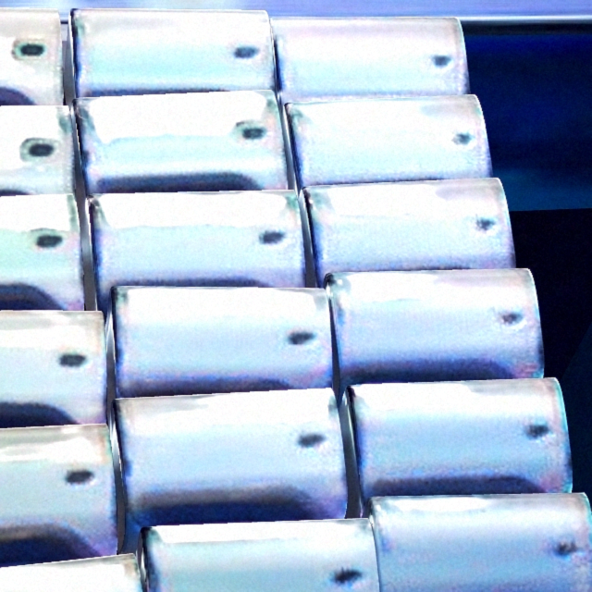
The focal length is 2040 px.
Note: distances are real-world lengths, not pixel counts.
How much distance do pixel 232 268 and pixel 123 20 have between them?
9.7cm

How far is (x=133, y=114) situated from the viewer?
63.8 centimetres

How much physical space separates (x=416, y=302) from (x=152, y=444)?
9.7 cm

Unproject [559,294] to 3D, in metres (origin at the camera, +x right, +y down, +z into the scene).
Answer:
(0.139, -0.001, 1.078)

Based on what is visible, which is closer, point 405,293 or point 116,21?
point 405,293

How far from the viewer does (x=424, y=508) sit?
577 mm

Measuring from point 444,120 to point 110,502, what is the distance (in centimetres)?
17.9

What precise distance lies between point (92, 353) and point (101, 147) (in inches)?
3.01

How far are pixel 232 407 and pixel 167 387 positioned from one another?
2.1 centimetres

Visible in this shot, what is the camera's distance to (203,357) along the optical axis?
596 mm

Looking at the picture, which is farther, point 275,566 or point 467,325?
point 467,325

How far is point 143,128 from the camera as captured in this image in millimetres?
637

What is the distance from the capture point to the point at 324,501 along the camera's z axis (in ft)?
1.91

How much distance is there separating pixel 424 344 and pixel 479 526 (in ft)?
0.21

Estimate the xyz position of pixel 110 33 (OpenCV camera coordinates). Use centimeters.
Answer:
(-6.0, -8.4, 65.5)

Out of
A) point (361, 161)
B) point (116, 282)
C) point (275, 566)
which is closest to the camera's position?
point (275, 566)

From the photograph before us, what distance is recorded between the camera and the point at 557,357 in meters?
1.14

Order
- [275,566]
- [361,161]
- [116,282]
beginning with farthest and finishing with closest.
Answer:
1. [361,161]
2. [116,282]
3. [275,566]

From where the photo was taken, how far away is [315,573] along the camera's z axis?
56.2 cm

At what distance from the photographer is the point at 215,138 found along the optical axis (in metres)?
0.64

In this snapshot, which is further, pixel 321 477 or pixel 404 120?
pixel 404 120

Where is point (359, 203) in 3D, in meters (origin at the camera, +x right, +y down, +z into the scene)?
(0.020, -0.029, 0.633)

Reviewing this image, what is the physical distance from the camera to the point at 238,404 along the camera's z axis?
1.920ft
